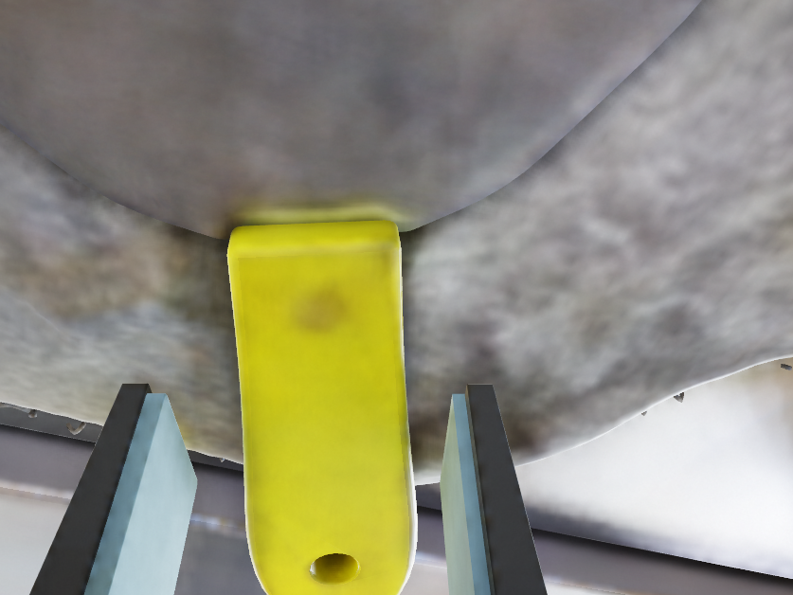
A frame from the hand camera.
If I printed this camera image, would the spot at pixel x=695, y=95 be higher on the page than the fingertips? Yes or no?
yes

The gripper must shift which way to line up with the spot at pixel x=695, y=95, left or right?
right

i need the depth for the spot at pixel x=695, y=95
94 mm

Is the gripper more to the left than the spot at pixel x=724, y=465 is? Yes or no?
yes

